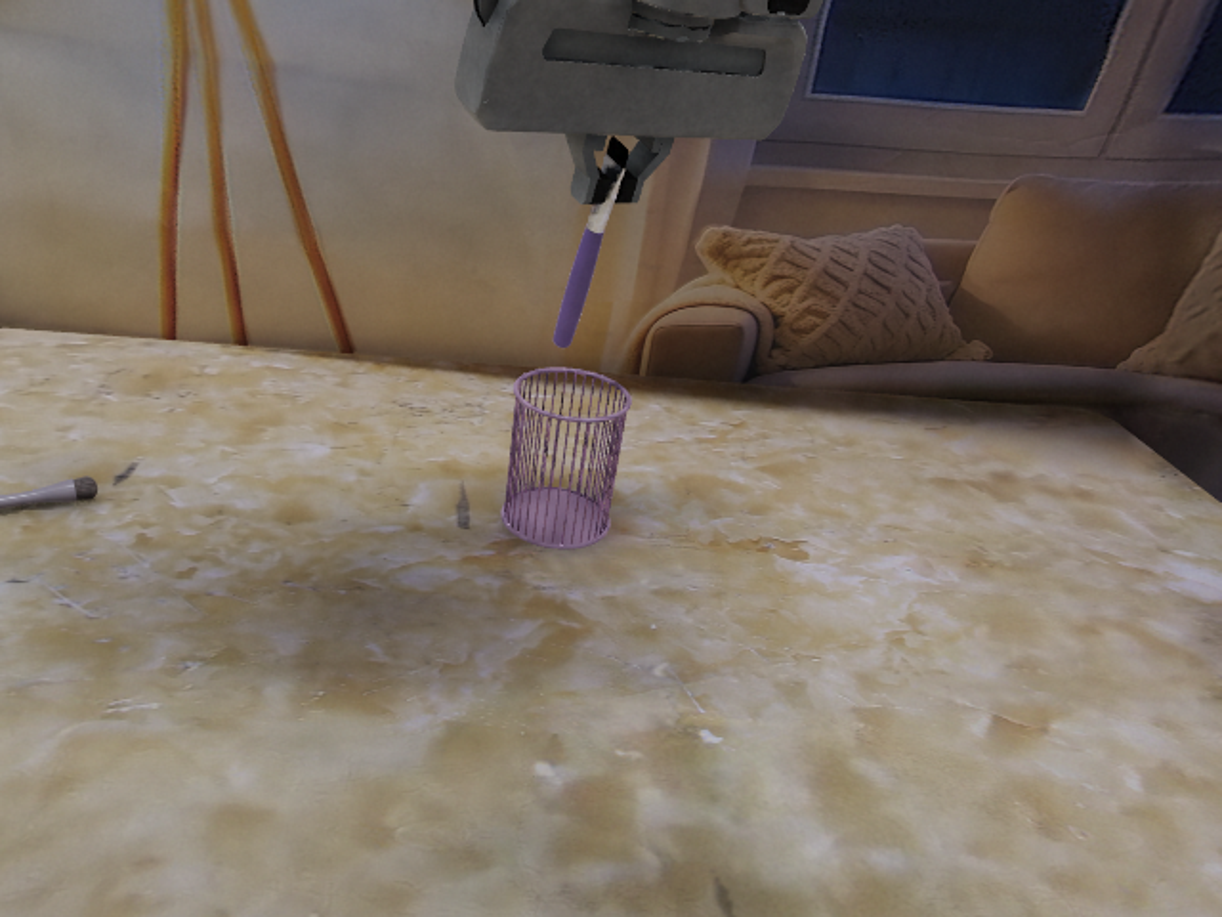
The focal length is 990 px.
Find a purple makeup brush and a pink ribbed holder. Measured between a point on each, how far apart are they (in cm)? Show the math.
Purple makeup brush: at (562, 337), depth ~ 63.9 cm
Pink ribbed holder: at (566, 532), depth ~ 68.1 cm
Difference across the image ~ 13.0 cm
Depth difference = 68.1 - 63.9 = 4.2 cm
Straight-line distance = sqrt(difference across the image**2 + depth difference**2) = sqrt(13.0**2 + 4.2**2) = 13.7 cm
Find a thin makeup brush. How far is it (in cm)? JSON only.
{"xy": [67, 493], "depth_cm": 62.6}
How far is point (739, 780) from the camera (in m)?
0.506
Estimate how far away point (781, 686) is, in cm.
57.5
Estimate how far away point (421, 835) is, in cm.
44.9
